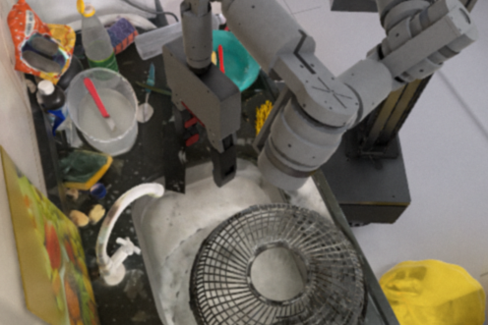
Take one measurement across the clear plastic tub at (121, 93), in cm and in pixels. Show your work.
Real span: about 20.8 cm
Edges: (101, 67), (101, 153)
Span in pixels = 153 - 67 = 86 px
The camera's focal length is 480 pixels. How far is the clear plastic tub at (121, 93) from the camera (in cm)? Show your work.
Distance from the camera = focal length * real span / span in pixels = 480 * 20.8 / 86 = 116.1 cm
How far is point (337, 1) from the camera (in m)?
1.01
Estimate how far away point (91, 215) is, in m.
1.01
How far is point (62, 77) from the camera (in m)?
1.09
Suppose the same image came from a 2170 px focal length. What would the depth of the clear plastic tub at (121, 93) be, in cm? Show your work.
Distance from the camera = focal length * real span / span in pixels = 2170 * 20.8 / 86 = 524.8 cm
